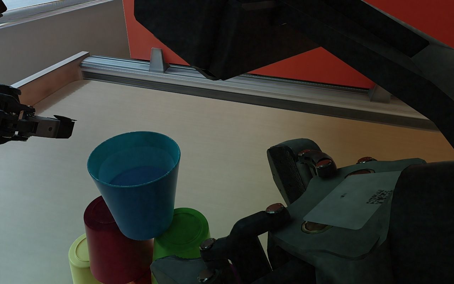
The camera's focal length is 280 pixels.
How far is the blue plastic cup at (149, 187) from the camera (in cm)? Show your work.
Real span ≈ 9.8 cm
Edges: (120, 134), (169, 225)
Apparent span = √((169 − 120)² + (225 − 134)²) = 103 px
Distance = focal length × real span / apparent span = 280 × 9.8 / 103 = 26.6 cm
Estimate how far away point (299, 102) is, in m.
0.83
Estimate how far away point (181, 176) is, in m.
0.57
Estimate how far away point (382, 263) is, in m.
0.08
